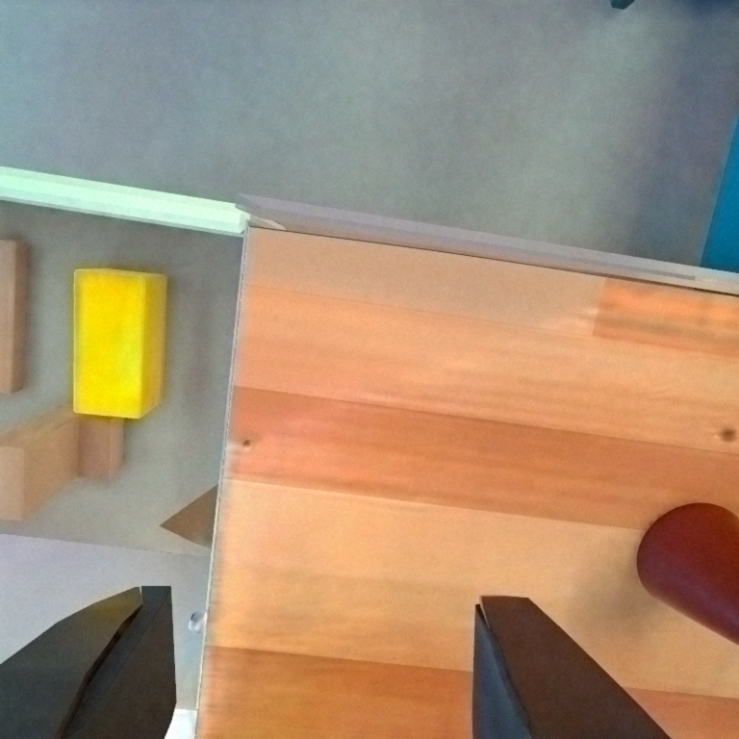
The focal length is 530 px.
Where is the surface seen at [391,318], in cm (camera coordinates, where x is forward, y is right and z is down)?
(15.9, 0.6, -1.5)

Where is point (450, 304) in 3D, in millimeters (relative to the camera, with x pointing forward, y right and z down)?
(159, 24, -19)

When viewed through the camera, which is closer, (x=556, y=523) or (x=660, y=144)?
(x=556, y=523)

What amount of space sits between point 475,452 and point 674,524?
0.221 feet

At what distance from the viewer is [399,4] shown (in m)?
0.626

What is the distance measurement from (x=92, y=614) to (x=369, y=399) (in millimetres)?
95

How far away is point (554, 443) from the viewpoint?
16.9cm

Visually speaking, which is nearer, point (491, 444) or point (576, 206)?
point (491, 444)

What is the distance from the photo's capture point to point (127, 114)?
0.637m

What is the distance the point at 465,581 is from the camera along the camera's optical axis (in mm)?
177

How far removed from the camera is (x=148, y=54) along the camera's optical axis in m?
0.625

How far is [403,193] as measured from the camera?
66.9 centimetres

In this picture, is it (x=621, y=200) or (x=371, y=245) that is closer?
(x=371, y=245)

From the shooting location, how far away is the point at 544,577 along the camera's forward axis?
17.8 cm

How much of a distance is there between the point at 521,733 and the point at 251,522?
0.121m

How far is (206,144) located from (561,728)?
70.1 centimetres

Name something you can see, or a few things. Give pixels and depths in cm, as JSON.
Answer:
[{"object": "yellow block", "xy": [115, 309], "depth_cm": 21.7}]

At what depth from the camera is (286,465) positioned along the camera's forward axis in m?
0.167
